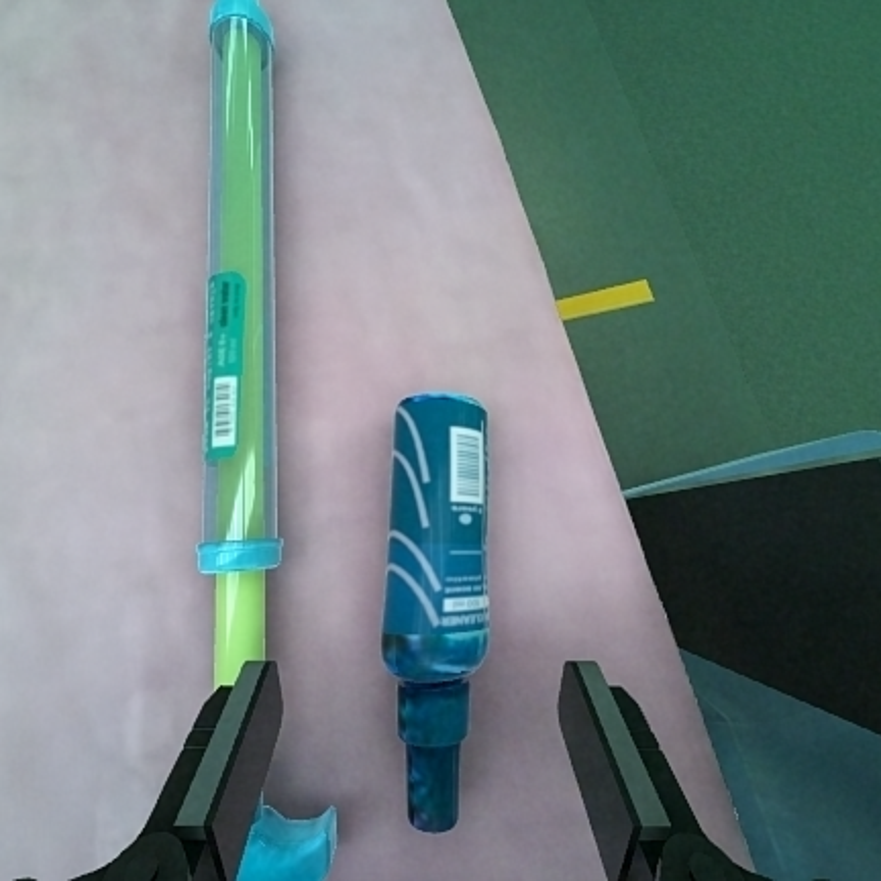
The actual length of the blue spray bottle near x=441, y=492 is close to 12.4 centimetres.
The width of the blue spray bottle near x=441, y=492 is 3.7 centimetres.
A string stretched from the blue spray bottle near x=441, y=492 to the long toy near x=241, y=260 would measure 13.1 centimetres.
